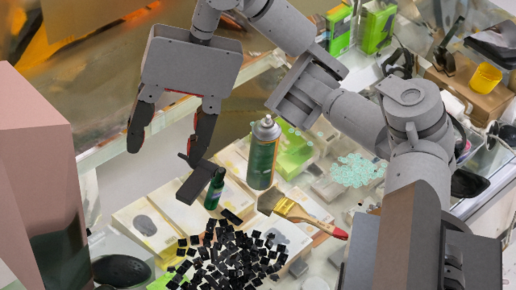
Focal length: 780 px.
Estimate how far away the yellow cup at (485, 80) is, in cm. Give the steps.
True size: about 5.6 cm
Edges: (474, 73), (494, 86)
Size in the image = sqrt((494 - 474)^2 + (86 - 73)^2) = 24 px
Depth = focal length * true size / size in the image = 780 * 5.6 / 24 = 182.0 cm
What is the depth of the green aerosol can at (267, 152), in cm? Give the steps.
True size: about 5.9 cm
Edges: (249, 151), (277, 154)
Size in the image = sqrt((277 - 249)^2 + (154 - 151)^2) = 28 px
Depth = focal length * true size / size in the image = 780 * 5.9 / 28 = 164.4 cm
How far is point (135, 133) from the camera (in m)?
1.567
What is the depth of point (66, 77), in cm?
253.2
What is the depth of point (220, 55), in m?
1.449
